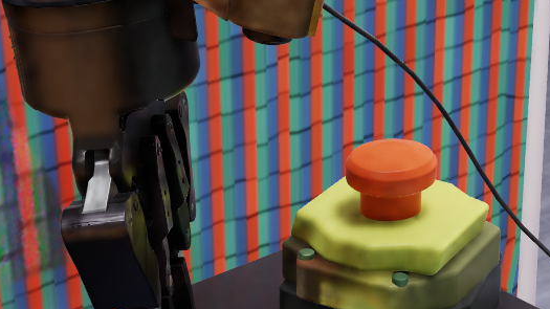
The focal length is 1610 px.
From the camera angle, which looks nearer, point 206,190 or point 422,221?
point 422,221

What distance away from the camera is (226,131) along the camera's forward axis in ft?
4.725

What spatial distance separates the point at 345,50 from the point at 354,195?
75.0cm

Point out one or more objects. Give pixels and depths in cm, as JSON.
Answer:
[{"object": "emergency stop button", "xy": [381, 229], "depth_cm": 72.4}]

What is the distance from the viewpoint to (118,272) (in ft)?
2.097

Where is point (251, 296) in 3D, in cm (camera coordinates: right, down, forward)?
(-1.1, 7.0, 79.4)

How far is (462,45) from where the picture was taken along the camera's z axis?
159.7cm

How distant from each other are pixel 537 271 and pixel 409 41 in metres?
1.133

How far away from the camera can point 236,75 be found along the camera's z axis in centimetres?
142.6

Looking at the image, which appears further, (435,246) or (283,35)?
(435,246)

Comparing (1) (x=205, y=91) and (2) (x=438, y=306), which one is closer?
(2) (x=438, y=306)

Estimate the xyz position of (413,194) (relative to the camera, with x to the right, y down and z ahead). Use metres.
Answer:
(0.063, 0.018, 0.731)

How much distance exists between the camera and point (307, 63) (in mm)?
1475

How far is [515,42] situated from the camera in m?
1.646

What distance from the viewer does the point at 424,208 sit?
0.743 m

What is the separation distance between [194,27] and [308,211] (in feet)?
0.462

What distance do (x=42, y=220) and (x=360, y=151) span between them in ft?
2.149

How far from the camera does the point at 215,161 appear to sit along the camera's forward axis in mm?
1443
